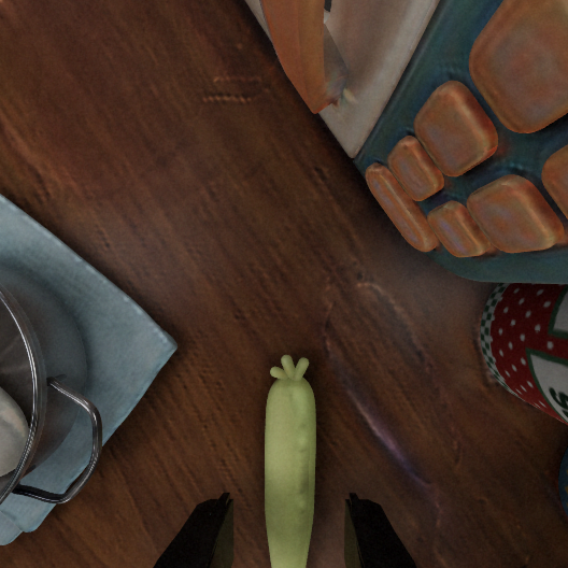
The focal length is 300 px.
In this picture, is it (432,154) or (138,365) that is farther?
(138,365)

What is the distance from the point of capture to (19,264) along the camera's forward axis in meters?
0.14

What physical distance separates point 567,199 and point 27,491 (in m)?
0.16

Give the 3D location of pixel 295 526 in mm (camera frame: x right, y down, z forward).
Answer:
(5, 96, 120)

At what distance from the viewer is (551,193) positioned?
0.05m

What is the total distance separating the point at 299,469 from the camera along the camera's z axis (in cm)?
11.9

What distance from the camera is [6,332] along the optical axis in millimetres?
134

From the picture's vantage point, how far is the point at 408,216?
0.341 ft

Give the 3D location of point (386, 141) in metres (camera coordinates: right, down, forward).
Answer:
(0.032, -0.044, 0.092)

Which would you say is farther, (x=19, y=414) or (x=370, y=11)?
(x=19, y=414)

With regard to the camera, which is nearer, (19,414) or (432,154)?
(432,154)

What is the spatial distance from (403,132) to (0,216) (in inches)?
6.33

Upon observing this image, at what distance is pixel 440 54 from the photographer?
0.06m

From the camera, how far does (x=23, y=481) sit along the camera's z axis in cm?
13.4

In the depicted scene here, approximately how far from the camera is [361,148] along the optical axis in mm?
111

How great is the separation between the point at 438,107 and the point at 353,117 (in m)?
0.05

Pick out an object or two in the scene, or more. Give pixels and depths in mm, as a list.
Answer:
- spoon [282, 435]: 119 mm

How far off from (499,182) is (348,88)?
6.0cm
